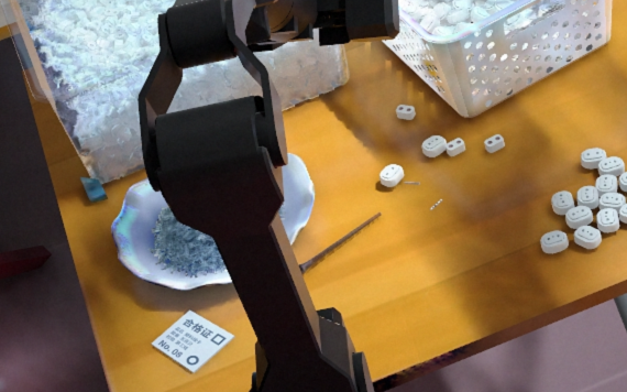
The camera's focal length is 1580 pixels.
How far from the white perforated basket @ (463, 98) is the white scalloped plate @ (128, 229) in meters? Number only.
0.33
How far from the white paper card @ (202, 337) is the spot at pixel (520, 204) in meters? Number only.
0.30
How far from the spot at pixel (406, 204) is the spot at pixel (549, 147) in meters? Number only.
0.14
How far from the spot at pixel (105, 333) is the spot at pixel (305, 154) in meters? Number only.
0.26
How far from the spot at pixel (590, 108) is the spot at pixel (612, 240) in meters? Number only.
0.17
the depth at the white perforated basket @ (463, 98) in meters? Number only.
1.47
